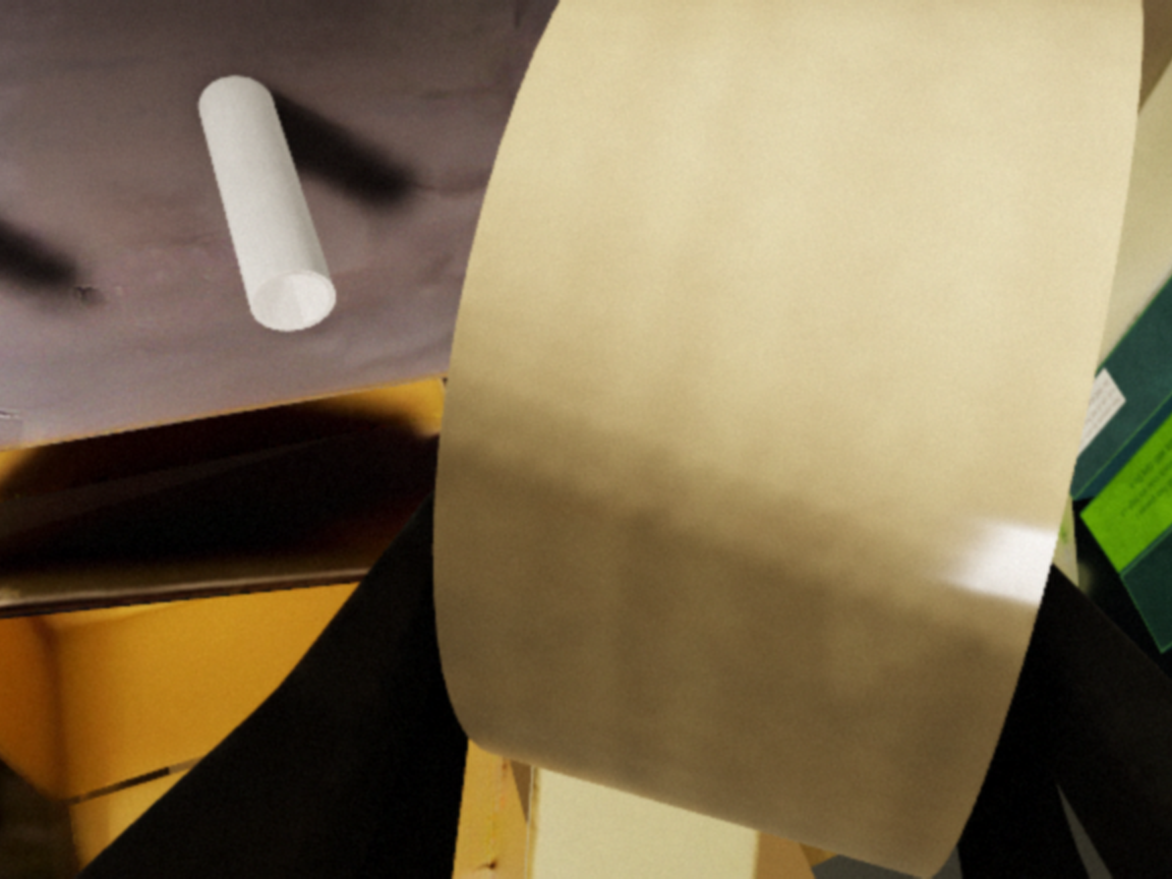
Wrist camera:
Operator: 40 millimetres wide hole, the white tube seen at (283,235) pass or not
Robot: Yes
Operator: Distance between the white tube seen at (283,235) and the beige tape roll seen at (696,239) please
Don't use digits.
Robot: Three hundred eleven millimetres
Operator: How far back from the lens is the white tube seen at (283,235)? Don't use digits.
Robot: Three hundred fifty-six millimetres
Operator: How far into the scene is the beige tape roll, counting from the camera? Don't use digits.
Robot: Seventy-eight millimetres
